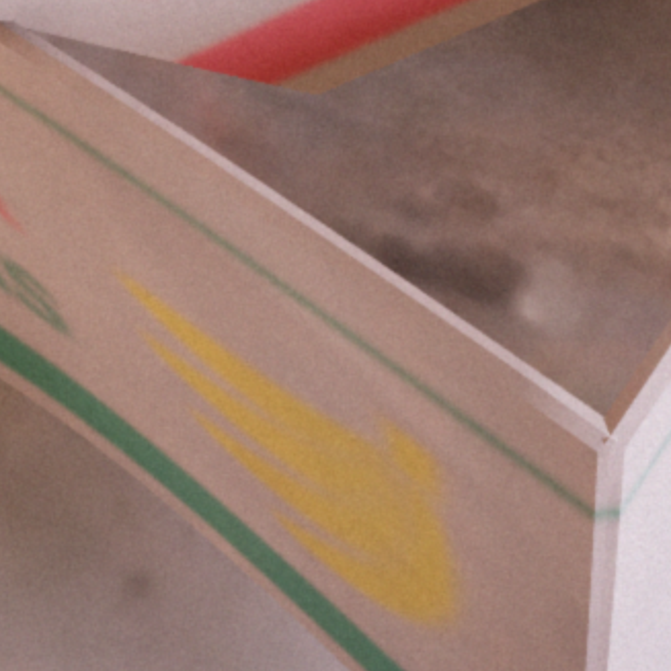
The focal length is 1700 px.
depth separation point (29, 52) to point (567, 152): 20.9 centimeters
point (485, 327) compared to point (257, 74), nearer: point (257, 74)
point (257, 74) → point (409, 290) length: 12.3 centimeters
more distant of point (261, 378) / point (163, 384): point (163, 384)
depth at point (409, 290): 26.4 centimeters
